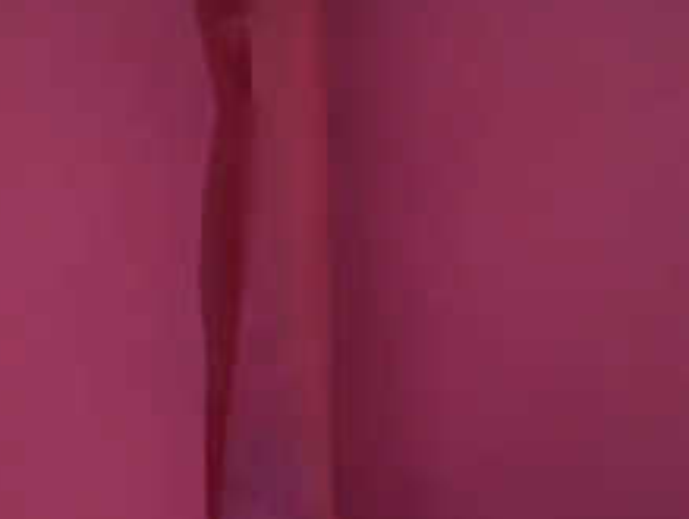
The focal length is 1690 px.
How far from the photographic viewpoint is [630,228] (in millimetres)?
145

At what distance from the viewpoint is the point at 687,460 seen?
0.457ft

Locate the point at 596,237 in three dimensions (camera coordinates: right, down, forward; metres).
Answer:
(0.021, -0.002, 0.147)

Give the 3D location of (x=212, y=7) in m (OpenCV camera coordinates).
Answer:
(-0.010, -0.019, 0.126)

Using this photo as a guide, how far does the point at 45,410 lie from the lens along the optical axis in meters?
0.183

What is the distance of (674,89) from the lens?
144 mm

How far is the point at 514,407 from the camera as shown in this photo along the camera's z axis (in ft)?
0.492

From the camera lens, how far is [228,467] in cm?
11.4

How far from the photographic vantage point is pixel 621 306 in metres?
0.144

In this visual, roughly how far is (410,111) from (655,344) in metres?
0.033

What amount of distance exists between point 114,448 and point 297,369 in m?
0.050

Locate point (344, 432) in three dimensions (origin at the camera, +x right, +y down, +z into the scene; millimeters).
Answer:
(0, 17, 161)

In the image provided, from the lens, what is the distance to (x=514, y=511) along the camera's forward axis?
0.149 meters

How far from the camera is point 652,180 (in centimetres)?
14.4
